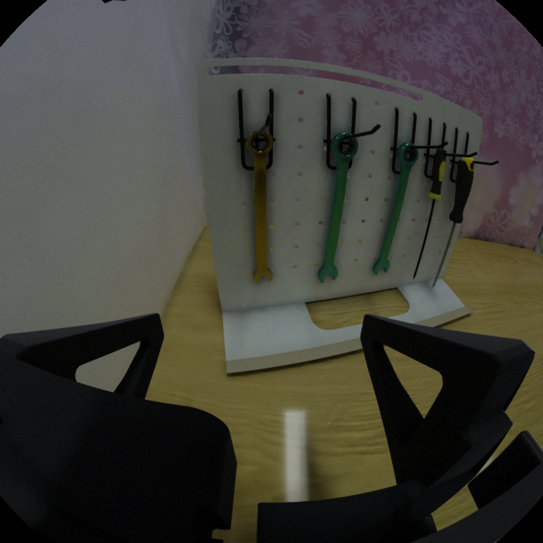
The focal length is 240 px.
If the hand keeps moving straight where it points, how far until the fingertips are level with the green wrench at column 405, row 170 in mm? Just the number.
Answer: 139
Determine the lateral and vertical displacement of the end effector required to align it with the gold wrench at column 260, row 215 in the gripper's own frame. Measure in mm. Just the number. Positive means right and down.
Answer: [-5, -38]
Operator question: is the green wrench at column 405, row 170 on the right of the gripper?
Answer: yes
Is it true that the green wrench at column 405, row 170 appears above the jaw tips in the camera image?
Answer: yes
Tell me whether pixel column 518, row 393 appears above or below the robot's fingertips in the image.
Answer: below
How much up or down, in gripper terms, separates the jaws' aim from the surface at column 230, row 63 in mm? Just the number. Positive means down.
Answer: -174
